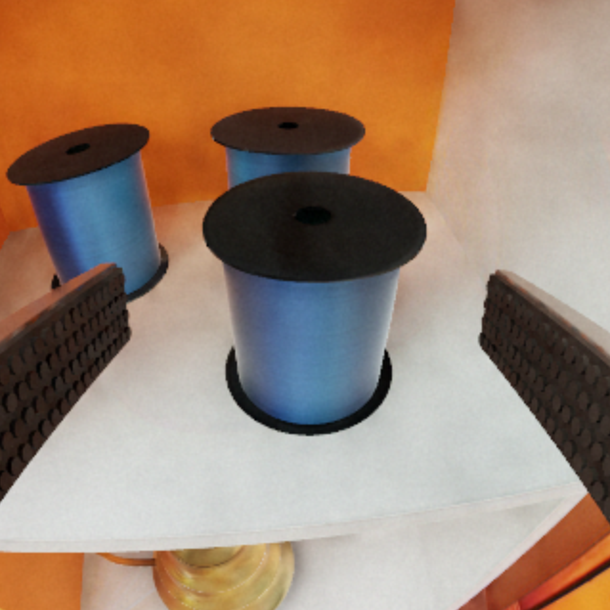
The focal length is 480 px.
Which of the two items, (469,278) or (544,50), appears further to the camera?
(469,278)

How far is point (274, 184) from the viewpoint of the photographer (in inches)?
8.65

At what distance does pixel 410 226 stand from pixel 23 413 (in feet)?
0.53

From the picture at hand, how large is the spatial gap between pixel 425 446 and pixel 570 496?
0.300 ft

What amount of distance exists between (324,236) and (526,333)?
10.6 cm

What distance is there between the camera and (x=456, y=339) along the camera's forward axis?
0.920 ft

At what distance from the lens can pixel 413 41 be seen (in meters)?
0.33

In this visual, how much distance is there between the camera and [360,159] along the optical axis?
1.305 feet

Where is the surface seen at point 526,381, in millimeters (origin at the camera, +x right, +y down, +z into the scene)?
(47, 15, 93)

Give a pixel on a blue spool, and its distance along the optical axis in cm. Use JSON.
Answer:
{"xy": [324, 270], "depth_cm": 16.7}

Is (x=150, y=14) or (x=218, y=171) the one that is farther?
(x=218, y=171)

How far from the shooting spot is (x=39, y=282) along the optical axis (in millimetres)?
326

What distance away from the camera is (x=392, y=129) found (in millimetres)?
381

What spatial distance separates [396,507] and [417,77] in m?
0.32

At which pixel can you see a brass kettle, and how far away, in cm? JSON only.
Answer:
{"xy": [203, 593], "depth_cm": 35.7}

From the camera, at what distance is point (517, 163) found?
0.26m

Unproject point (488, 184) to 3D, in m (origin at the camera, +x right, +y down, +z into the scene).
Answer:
(0.122, -0.085, 0.304)

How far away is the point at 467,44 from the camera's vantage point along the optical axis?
30.4cm

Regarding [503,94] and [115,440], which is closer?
[115,440]
